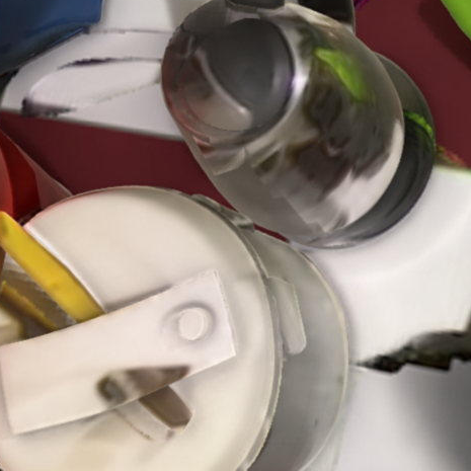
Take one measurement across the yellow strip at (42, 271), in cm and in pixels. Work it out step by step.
True span ≈ 2.0 cm
Endpoints: (34, 280), (56, 258)
Span in the image = √((56 - 34)² + (280 - 258)²) = 31 px
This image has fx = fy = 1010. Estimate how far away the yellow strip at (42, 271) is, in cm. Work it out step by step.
Depth = focal length × true span / span in the image = 1010 × 2.0 / 31 = 65.2 cm
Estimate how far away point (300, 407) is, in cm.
65.1
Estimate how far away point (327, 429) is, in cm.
70.4
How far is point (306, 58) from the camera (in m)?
0.611
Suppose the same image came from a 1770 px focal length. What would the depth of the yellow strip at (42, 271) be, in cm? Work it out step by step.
Depth = focal length × true span / span in the image = 1770 × 2.0 / 31 = 114.2 cm
